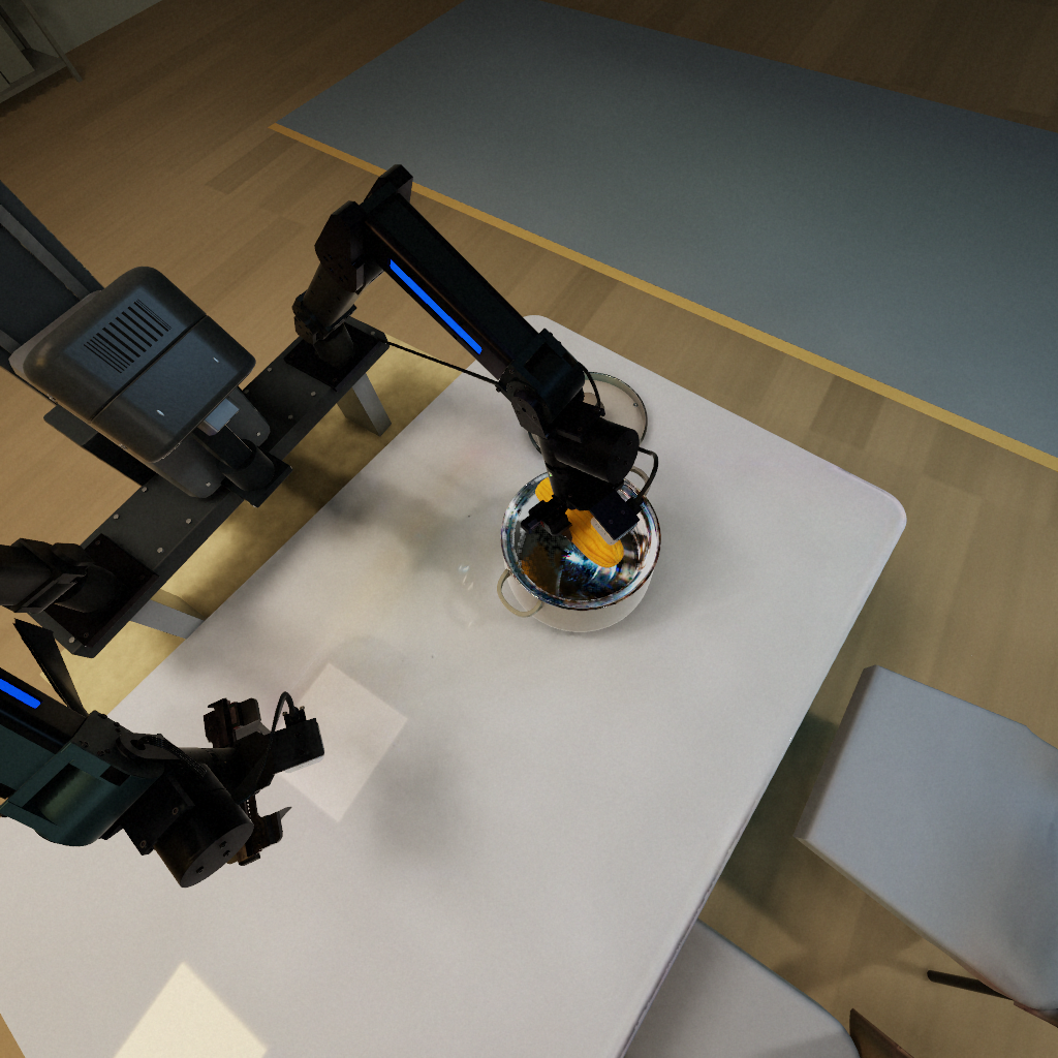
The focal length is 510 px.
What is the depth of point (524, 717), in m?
0.789
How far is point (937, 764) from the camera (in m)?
0.969
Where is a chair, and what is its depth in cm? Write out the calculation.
Location: (913, 812)
Opposite edges: (922, 937), (1011, 719)
Apparent size = √((1011 - 922)² + (937 - 719)²) = 235 px
Actual size ≈ 44.0 cm
Depth = focal length · actual size / apparent size = 510 · 44.0 / 235 = 95.5 cm
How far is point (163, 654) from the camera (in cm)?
89.8
